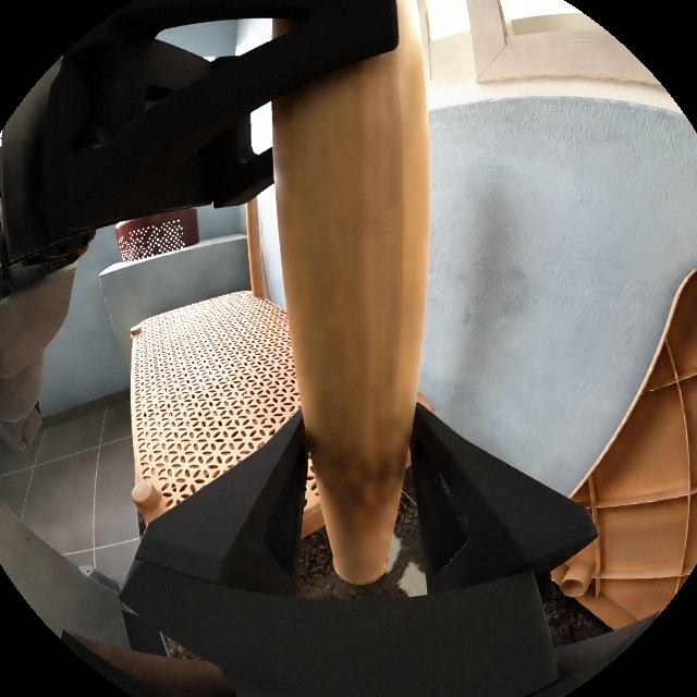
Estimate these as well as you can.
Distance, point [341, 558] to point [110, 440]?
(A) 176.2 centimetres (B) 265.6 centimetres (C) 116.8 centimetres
(A)
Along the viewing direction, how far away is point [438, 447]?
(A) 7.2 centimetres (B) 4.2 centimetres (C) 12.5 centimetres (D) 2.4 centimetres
(A)
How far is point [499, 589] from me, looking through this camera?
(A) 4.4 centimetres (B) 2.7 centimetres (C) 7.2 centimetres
(B)
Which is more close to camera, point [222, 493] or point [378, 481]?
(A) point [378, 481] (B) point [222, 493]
(B)
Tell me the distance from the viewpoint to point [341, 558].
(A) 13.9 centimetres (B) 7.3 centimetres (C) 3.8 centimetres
(A)
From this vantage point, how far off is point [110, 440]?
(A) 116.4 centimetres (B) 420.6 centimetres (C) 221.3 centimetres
(A)
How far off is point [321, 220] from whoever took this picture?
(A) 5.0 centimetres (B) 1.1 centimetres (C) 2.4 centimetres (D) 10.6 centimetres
(A)
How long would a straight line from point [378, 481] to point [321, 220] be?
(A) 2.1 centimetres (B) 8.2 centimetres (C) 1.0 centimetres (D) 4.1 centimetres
(B)
